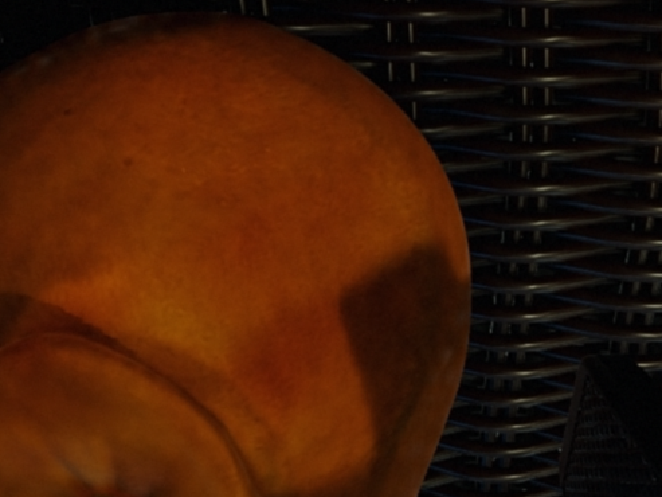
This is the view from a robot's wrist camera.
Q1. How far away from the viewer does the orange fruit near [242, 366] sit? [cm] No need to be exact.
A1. 9cm

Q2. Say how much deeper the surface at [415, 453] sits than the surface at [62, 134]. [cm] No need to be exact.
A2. 3cm

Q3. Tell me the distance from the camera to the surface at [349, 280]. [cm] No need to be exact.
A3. 11cm

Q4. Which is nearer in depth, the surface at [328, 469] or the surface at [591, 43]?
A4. the surface at [328, 469]

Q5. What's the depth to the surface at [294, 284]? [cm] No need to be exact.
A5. 10cm

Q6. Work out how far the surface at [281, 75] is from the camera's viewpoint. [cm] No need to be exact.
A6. 11cm

